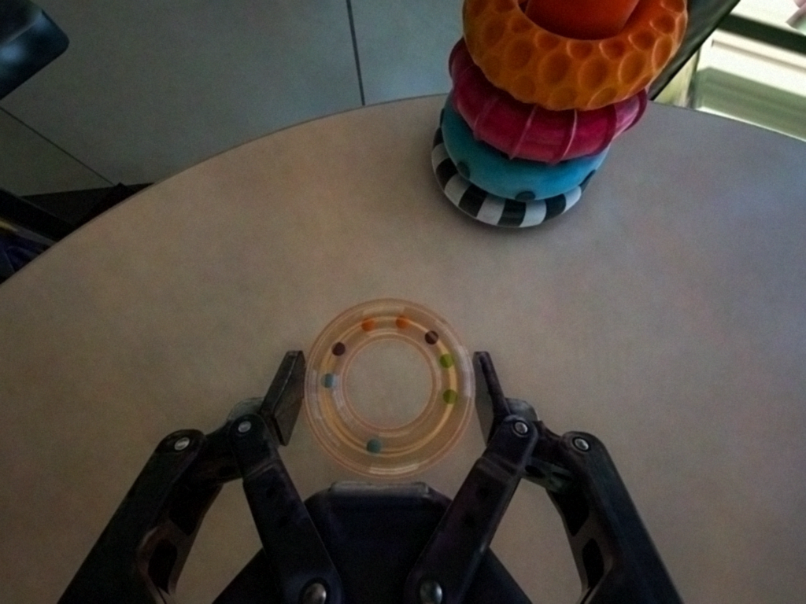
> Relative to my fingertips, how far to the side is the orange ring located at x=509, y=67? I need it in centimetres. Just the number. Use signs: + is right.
4.8
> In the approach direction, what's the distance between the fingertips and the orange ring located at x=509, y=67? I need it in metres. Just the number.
0.026
